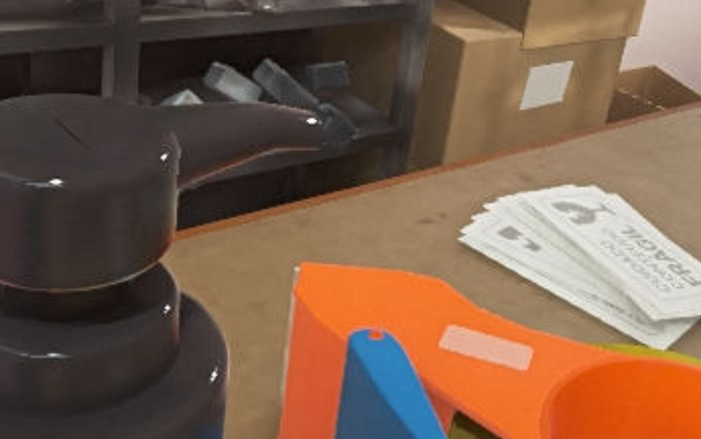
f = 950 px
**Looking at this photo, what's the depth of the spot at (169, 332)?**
4.3 in

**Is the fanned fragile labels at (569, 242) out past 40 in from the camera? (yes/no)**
no

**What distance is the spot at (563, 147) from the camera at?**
20.3 in

